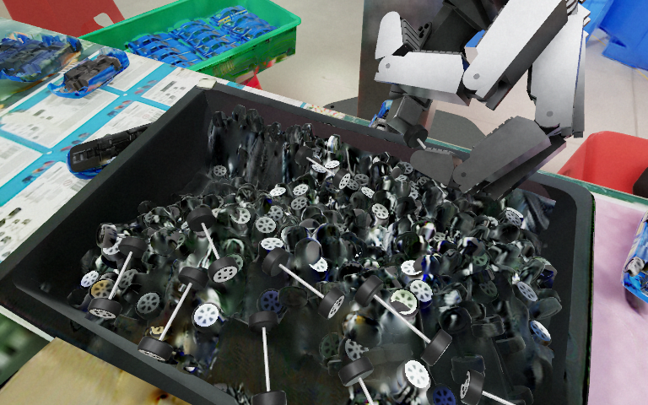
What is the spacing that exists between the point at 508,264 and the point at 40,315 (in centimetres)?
36.5

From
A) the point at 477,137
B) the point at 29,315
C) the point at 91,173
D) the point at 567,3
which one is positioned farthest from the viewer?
the point at 477,137

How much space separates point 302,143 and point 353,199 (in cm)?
11.0

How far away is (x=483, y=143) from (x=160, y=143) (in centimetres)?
34.2

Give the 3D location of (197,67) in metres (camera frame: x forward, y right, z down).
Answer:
(0.903, -0.319, -0.340)

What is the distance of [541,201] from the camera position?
1.125 ft

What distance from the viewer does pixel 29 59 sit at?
0.609m

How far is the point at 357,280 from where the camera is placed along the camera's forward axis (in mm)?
230

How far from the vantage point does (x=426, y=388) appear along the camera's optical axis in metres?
0.210

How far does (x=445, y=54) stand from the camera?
0.189m

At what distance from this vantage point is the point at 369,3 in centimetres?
55.2

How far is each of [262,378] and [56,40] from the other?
73.8 cm

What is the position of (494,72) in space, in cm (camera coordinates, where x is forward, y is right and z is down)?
(17.5, 8.3, -6.3)

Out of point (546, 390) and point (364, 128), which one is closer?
point (546, 390)

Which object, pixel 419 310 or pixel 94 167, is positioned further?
pixel 94 167

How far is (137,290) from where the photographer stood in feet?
0.910

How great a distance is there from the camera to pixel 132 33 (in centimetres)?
108.4

